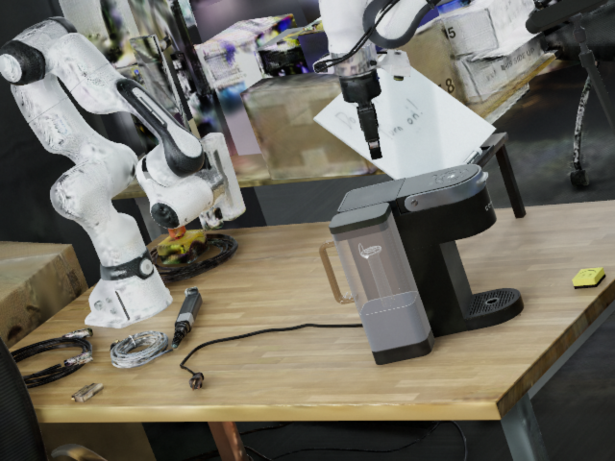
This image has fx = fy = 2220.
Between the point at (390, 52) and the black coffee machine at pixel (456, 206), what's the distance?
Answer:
33 centimetres
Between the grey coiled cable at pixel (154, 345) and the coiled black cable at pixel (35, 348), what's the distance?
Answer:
39 centimetres
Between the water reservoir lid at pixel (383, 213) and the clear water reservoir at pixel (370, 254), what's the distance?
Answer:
9 centimetres
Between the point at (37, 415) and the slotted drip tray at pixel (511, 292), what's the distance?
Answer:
110 centimetres
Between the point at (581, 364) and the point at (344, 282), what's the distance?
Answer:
123 centimetres
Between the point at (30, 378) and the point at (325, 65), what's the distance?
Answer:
120 centimetres
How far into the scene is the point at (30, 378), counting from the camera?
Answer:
501 centimetres
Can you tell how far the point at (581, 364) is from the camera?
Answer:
594 centimetres
